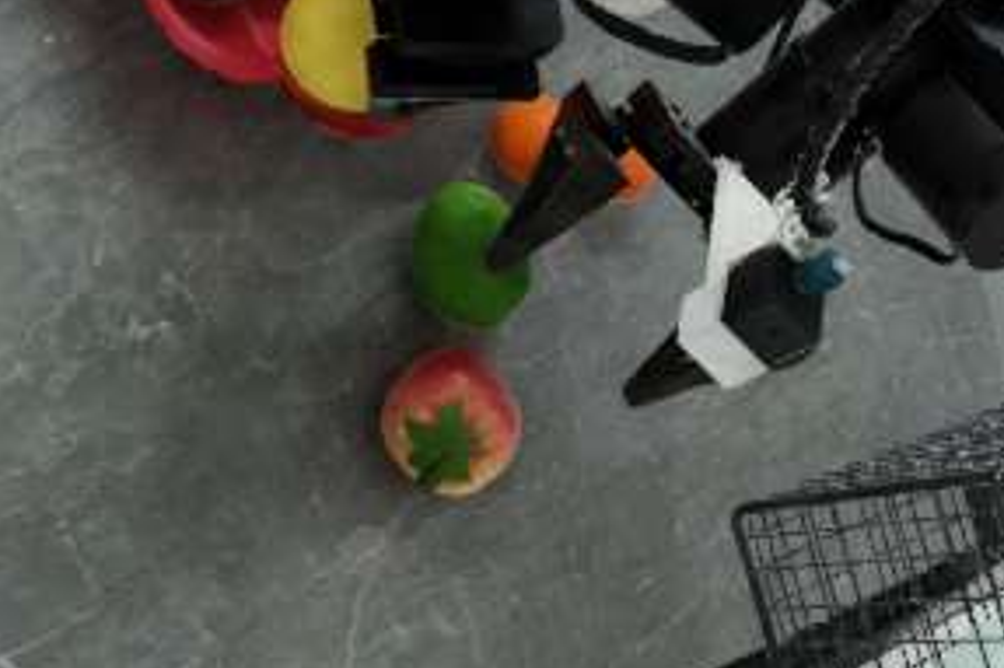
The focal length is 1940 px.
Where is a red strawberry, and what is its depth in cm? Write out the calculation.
Pixel: (474, 428)
Edge pixels: (409, 367), (495, 475)
Span in pixels = sqrt((495 - 409)^2 + (475 - 367)^2) = 138 px
Actual span: about 5.9 cm
Depth = focal length * actual span / span in pixels = 1940 * 5.9 / 138 = 82.9 cm
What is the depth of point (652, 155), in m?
0.81
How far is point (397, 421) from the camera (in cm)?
82.3
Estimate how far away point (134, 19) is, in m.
0.80
